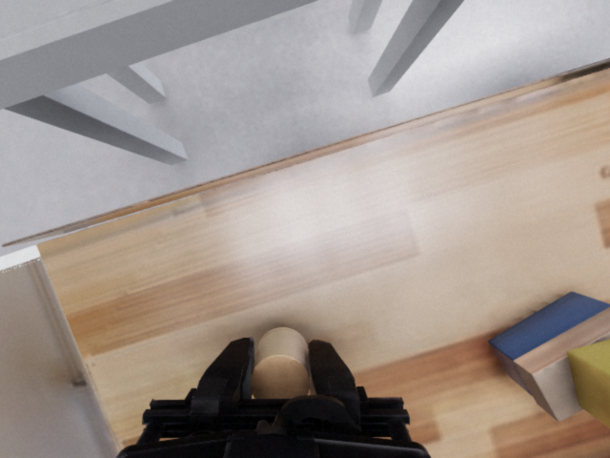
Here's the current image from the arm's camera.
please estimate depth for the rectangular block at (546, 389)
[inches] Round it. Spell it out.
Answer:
six inches
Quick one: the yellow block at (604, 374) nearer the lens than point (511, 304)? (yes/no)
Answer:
yes
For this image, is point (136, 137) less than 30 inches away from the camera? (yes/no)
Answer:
yes
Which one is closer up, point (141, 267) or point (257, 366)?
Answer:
point (257, 366)
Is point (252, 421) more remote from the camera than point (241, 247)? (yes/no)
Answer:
no
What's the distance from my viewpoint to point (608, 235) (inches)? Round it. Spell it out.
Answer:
eight inches
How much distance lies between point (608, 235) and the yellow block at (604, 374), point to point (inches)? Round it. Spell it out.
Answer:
four inches
